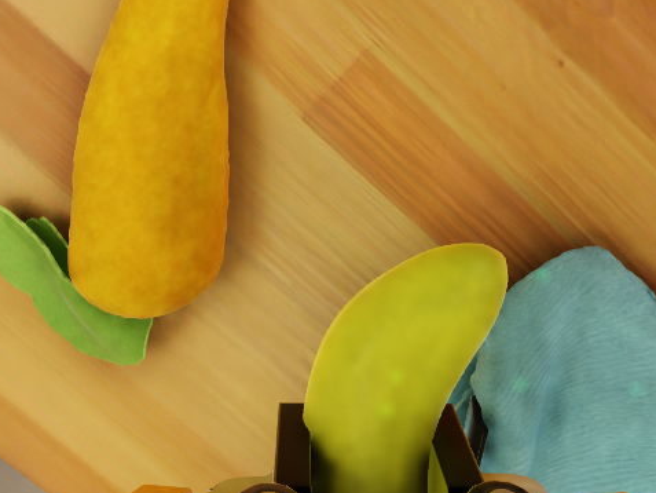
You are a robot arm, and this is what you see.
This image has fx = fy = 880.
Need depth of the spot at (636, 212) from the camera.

Approx. 24.6 centimetres

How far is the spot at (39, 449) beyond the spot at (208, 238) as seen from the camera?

Approx. 4.5 centimetres

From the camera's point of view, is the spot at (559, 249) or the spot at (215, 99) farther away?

The spot at (559, 249)

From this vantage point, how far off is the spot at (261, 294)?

Approx. 24.9 centimetres

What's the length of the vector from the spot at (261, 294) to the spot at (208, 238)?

Approx. 3.9 centimetres

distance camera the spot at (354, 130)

Approx. 23.8 centimetres

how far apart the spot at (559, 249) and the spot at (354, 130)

Approx. 6.7 centimetres

